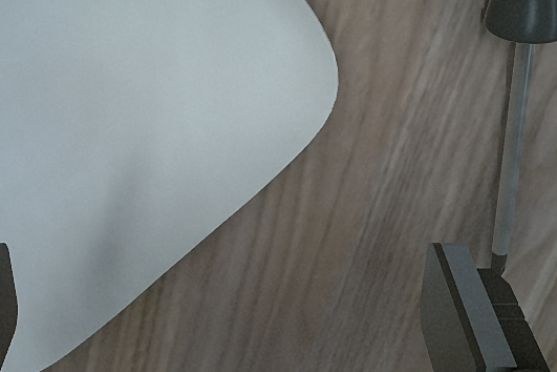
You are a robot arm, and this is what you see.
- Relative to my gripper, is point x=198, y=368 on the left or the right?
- left
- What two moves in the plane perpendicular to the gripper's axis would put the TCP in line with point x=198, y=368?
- left 0.015 meters; down 0.153 meters
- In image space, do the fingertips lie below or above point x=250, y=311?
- above
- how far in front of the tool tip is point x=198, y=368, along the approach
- approx. 0.126 meters
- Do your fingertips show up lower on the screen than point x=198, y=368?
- no
